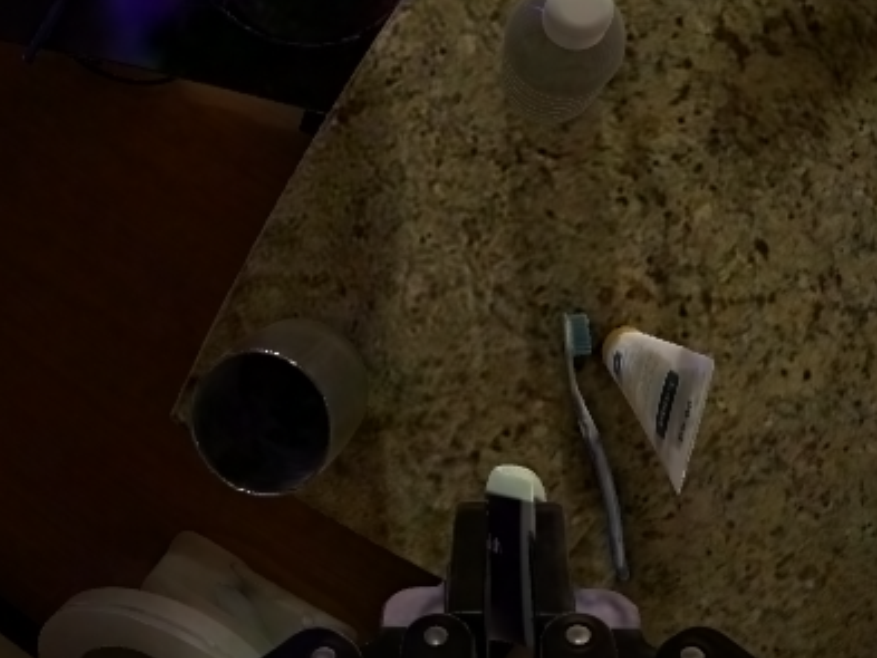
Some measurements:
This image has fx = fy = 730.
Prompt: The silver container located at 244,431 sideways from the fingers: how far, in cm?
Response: left by 16.2 cm

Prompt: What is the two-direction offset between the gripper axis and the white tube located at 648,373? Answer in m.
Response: right by 0.068 m; down by 0.055 m

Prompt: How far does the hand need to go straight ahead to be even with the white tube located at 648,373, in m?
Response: 0.195 m

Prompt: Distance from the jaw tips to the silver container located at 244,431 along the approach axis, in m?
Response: 0.232 m

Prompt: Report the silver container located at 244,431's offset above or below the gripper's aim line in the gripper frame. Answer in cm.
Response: down by 11.3 cm

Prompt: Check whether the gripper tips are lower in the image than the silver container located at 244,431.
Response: yes

